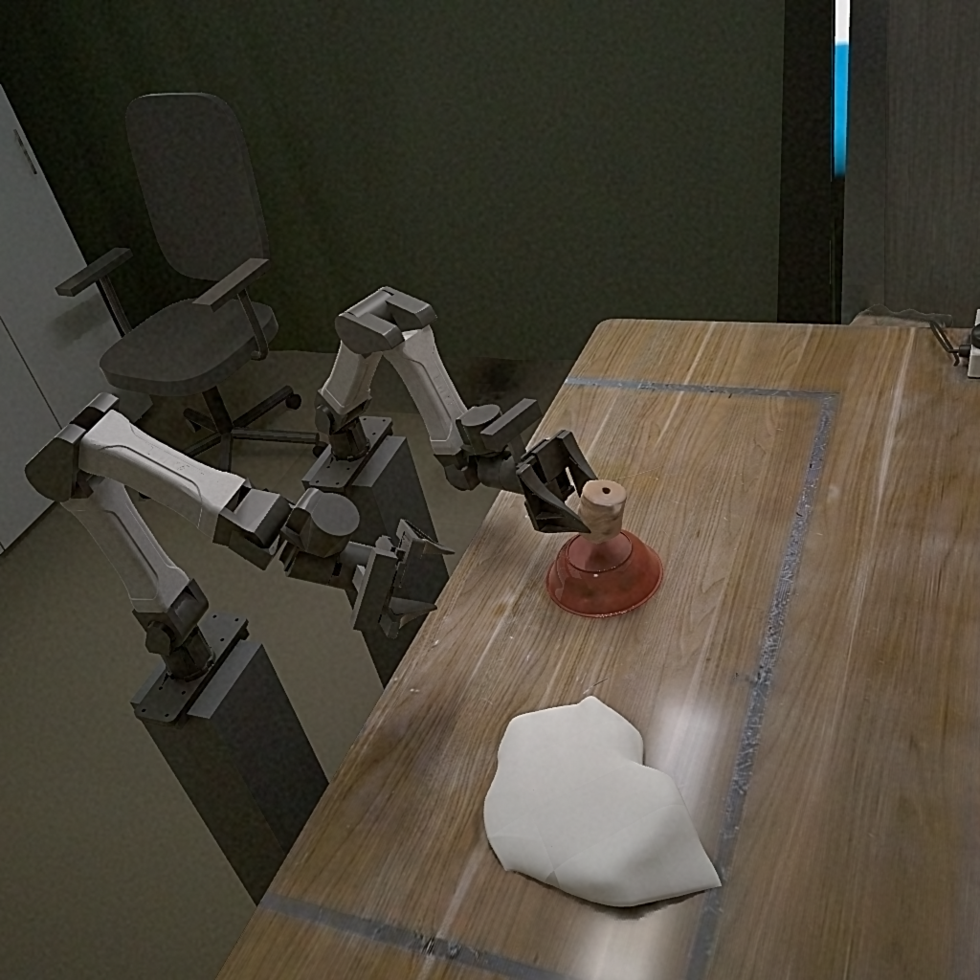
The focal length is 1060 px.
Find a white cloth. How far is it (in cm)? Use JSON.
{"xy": [592, 790], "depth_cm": 118.0}
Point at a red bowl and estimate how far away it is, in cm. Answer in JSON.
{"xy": [632, 563], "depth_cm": 143.9}
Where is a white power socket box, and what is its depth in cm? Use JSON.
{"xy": [972, 349], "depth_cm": 165.8}
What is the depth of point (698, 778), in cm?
120.8
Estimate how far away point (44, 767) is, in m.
2.633
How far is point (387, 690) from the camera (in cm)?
141.1
